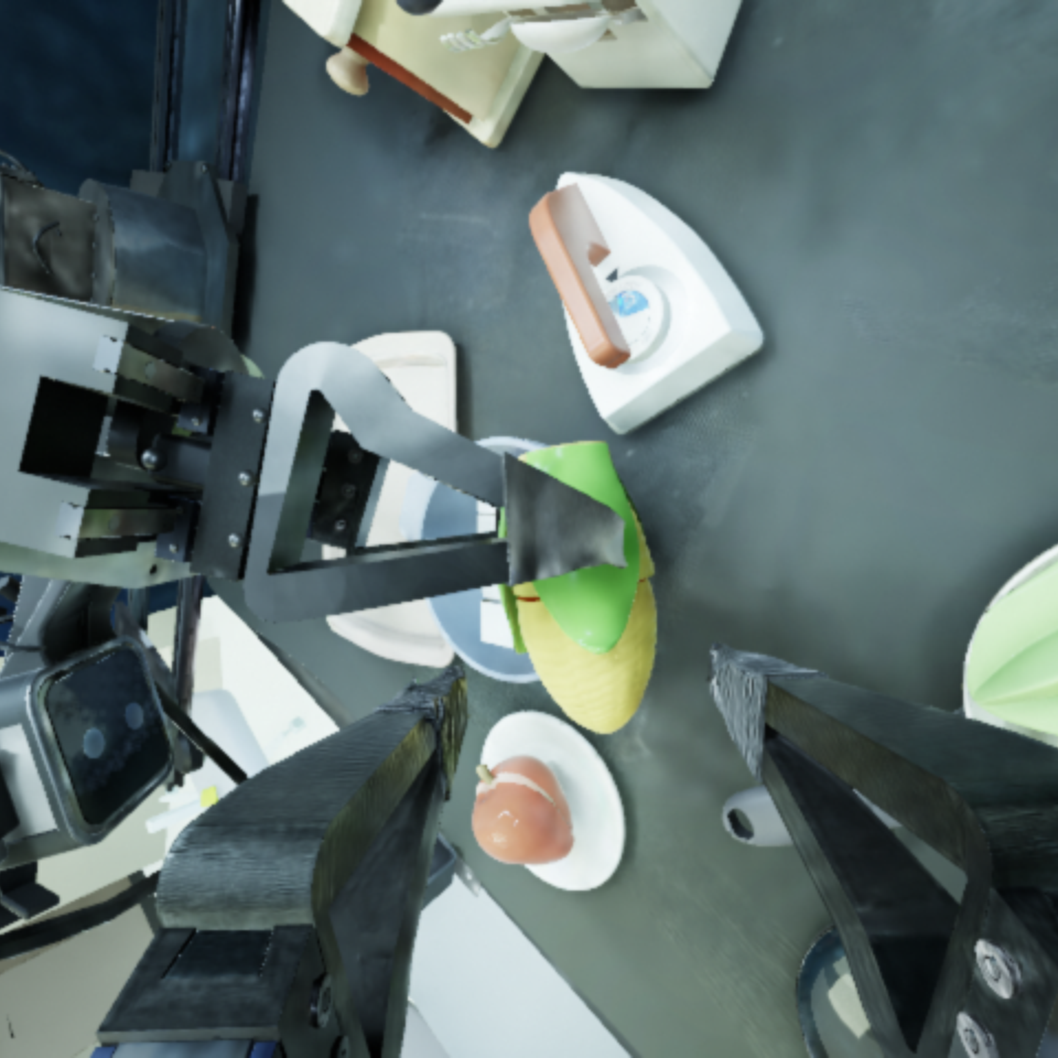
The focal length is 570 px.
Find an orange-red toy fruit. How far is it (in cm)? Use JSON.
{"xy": [541, 781], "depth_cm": 29.9}
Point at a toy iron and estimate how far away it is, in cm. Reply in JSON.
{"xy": [671, 336], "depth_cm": 24.0}
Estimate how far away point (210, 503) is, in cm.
10.6
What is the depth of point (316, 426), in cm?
11.4
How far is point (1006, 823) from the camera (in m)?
0.062
